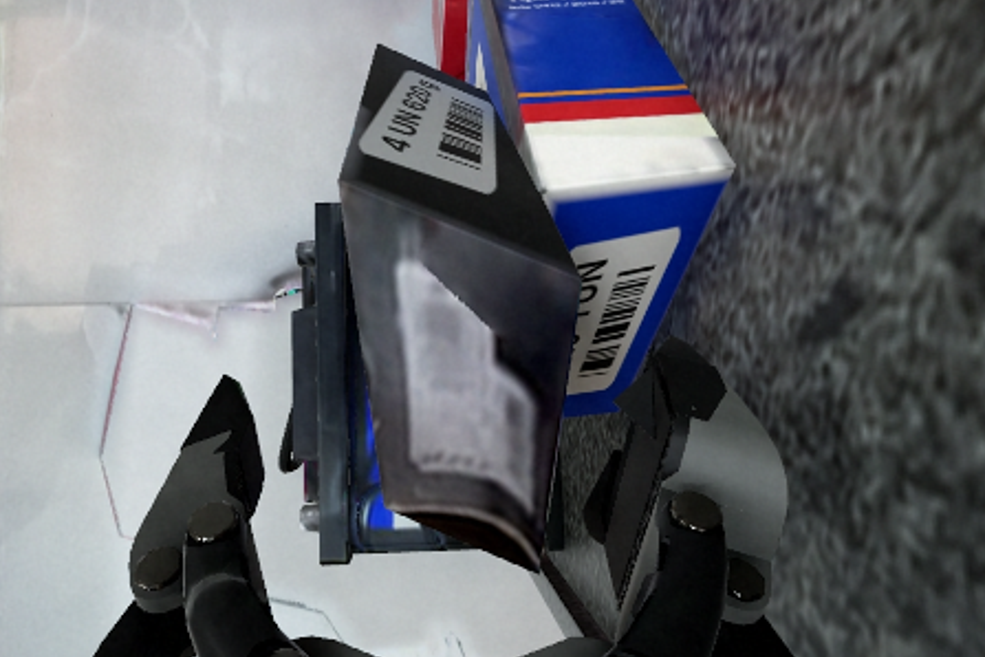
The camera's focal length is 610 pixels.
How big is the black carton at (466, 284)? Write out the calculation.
Actual size ≈ 16.8 cm
Edge pixels: (437, 70), (505, 559)
Size in pixels = sqrt((505 - 437)^2 + (559 - 70)^2) = 494 px
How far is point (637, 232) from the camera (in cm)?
17.8
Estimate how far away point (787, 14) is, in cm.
14.4
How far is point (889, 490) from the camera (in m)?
0.116
